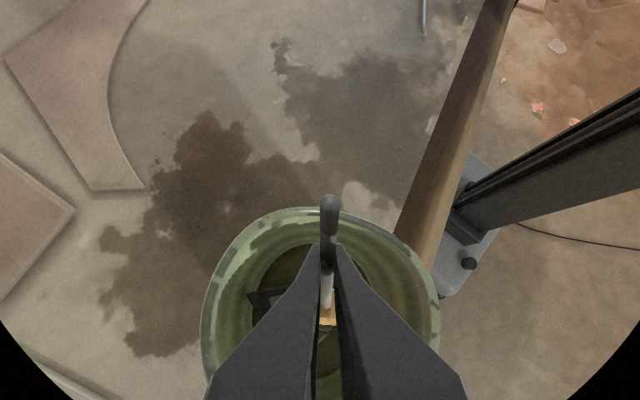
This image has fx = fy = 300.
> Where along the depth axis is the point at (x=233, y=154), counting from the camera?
That's 39.8cm.
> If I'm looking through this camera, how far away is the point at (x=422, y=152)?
41.6cm or so.
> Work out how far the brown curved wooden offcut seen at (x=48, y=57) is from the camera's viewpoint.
It's roughly 41.4cm from the lens.
